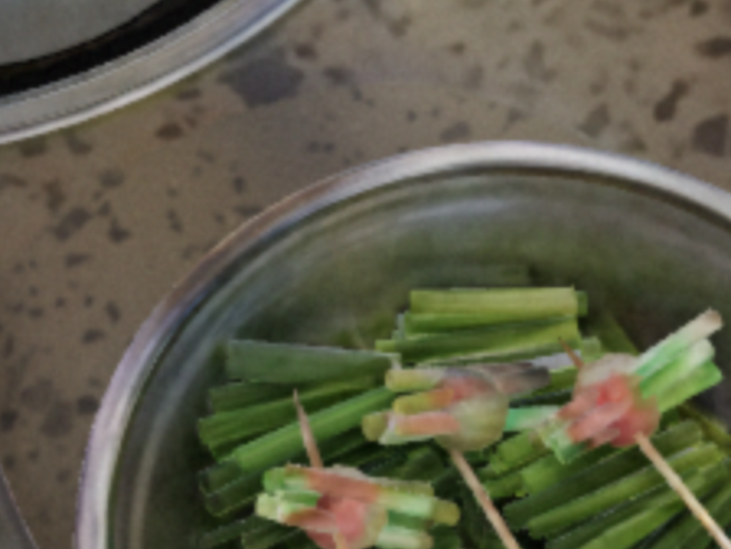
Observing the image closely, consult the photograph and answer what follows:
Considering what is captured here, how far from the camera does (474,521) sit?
0.549m

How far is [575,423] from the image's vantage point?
532mm

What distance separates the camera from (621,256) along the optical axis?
1.880 feet

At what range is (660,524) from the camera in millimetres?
545

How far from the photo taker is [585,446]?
0.537 meters

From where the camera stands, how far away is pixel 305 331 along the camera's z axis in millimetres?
575

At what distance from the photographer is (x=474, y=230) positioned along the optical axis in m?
0.576

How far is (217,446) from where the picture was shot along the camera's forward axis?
55.5 centimetres
